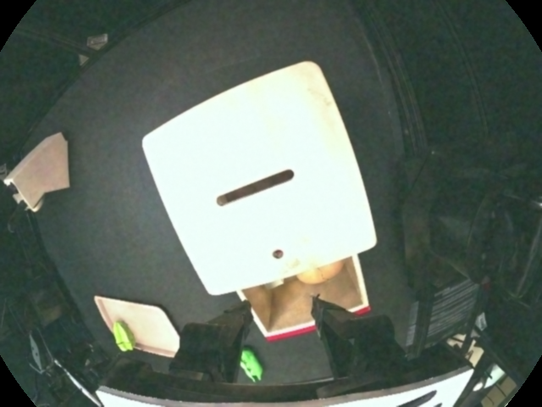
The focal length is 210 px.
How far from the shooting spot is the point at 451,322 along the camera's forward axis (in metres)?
0.293

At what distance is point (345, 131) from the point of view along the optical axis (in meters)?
0.136

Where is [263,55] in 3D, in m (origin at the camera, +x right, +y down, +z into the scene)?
(-0.009, -0.186, 0.224)

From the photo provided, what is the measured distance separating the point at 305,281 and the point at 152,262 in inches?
9.53

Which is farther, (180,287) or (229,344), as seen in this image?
(180,287)

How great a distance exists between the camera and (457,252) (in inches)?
6.29

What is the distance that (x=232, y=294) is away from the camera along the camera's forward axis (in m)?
0.300

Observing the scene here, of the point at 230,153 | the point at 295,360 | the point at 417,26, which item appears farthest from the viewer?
the point at 295,360

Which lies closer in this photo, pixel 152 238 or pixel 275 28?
pixel 275 28

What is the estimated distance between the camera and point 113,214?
0.948ft

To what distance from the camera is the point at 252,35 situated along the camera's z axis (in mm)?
218

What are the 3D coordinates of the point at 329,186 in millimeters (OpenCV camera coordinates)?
(41, -12, 146)

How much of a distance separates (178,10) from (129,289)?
48.9 cm

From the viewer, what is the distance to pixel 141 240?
29.4cm

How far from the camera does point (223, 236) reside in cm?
16.0

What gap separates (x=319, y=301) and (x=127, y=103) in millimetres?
354

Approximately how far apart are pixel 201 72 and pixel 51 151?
31.0 cm

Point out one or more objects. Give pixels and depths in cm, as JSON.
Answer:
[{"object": "knife block", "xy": [37, 177], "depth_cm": 20.3}, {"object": "beige tray", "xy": [160, 329], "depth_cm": 33.3}]
